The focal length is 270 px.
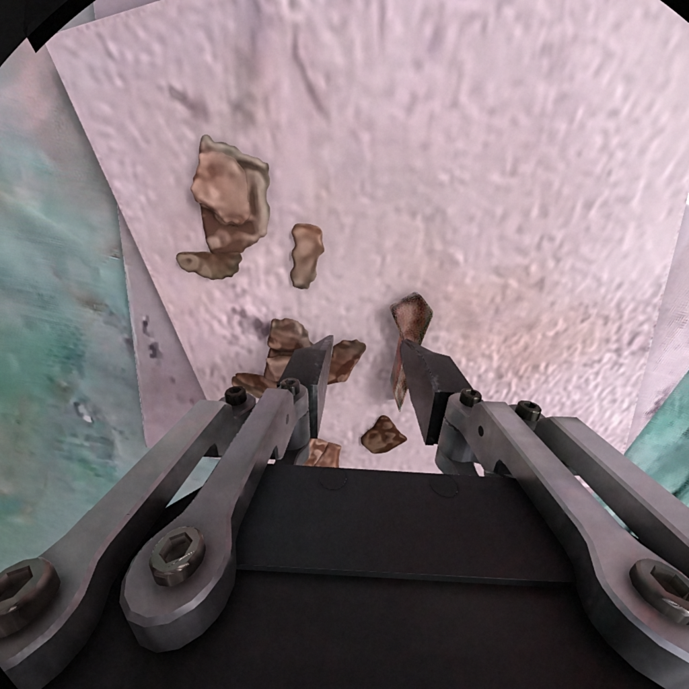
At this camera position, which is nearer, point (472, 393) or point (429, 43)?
point (472, 393)

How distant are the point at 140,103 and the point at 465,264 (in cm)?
16.7

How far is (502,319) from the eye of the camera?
0.498 feet

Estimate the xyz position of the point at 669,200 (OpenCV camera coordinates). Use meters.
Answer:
(0.152, -0.068, 0.128)

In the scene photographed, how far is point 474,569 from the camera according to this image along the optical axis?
0.114 feet

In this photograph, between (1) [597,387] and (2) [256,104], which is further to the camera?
(1) [597,387]

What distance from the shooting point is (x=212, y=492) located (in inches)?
1.48

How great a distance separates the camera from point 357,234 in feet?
0.450

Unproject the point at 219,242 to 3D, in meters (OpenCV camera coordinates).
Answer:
(-0.063, -0.051, 0.136)

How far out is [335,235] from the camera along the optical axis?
0.452 feet

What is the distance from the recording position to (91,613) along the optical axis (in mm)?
28

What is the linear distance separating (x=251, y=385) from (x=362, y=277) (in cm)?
9.3

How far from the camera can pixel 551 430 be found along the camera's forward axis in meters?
0.056

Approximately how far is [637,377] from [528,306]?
0.283ft

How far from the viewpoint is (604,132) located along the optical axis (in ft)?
0.389

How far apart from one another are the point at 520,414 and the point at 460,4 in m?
0.153

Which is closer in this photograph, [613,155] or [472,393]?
[472,393]

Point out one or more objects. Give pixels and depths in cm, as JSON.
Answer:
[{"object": "lumpy brown fragment", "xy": [225, 194], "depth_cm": 12.5}]
